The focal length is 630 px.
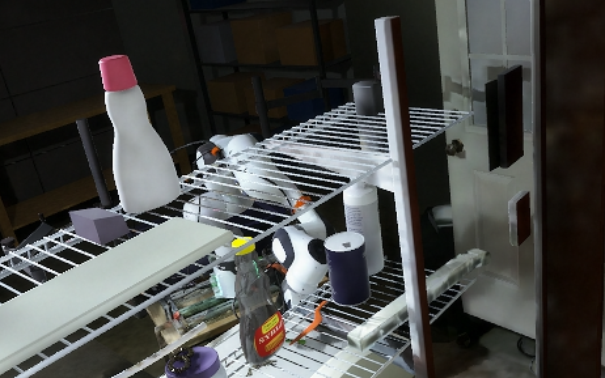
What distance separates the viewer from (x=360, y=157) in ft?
3.432

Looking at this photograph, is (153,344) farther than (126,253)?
Yes

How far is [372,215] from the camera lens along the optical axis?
137.9cm

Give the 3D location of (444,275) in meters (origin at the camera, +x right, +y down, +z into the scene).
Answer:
(0.301, 0.183, 1.314)

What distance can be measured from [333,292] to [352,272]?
75mm

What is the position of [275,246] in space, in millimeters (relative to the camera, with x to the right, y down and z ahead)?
(-69, 149, 1631)

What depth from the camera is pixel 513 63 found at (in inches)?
91.47

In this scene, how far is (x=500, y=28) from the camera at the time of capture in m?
2.314

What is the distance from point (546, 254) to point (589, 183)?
23.0cm

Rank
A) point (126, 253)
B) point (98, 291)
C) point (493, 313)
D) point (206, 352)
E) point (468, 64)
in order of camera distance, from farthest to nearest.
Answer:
point (493, 313) > point (468, 64) > point (206, 352) > point (126, 253) > point (98, 291)

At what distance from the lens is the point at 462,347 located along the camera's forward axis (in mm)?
3044

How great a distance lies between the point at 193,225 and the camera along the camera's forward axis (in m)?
0.839

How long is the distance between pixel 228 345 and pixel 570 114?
1.105 meters

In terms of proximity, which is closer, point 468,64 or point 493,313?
point 468,64

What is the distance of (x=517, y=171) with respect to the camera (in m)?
2.484

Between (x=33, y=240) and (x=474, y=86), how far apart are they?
170.7cm

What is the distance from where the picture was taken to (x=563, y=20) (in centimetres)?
131.5
